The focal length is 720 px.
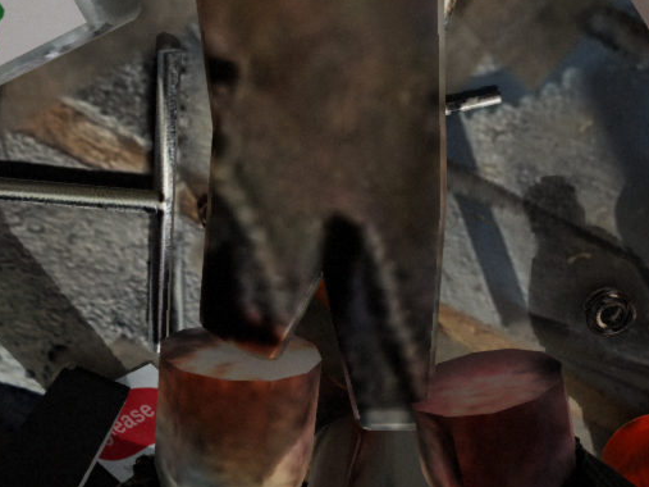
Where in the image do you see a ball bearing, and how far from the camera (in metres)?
(622, 319), 0.408 metres

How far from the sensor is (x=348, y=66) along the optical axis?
0.076 metres

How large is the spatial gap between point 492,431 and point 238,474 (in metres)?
0.029

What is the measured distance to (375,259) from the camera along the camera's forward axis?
0.080m

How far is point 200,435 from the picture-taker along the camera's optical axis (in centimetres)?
7.9

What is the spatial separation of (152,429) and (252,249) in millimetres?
420

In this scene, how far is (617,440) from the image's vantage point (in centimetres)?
43.5

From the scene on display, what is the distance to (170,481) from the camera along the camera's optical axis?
8.3 centimetres

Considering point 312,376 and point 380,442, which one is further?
point 380,442

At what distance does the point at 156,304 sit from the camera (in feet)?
1.402

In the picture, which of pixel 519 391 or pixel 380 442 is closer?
pixel 519 391

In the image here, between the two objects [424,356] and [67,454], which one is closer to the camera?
[424,356]

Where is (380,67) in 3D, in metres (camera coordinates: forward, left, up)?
(0.076, -0.006, 0.018)

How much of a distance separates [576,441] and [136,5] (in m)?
0.327

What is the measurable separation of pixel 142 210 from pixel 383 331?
13.33 inches

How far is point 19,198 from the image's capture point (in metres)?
0.404

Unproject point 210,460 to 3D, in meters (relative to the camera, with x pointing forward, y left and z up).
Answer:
(0.080, 0.013, -0.024)

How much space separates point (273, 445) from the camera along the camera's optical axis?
0.081 m
